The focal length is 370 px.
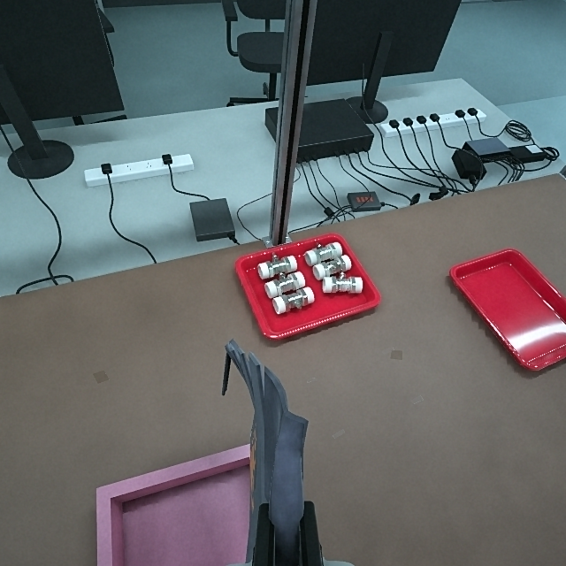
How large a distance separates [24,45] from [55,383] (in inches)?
35.35

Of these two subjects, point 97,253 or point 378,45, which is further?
point 378,45

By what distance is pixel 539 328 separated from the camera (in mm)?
1001

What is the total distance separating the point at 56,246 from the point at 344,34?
117.8cm

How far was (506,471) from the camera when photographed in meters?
0.79

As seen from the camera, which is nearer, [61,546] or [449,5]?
[61,546]

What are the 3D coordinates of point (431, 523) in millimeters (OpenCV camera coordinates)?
(287, 466, 722)

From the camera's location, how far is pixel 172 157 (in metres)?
1.26

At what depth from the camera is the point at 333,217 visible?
1.18 m

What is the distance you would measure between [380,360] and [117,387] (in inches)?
24.15

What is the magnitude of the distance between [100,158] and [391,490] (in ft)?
4.28

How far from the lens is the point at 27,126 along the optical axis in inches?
44.90

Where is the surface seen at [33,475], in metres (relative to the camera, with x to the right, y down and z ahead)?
(-0.479, 0.369, 0.715)

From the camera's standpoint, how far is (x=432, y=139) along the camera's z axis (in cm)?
151.1

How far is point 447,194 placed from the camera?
4.290ft

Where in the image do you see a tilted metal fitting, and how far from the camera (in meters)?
[350, 285], 0.991 meters

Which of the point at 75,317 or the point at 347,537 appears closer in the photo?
the point at 347,537

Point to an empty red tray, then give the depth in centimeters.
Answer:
(508, 276), 109.9 centimeters

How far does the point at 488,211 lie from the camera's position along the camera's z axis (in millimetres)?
1265
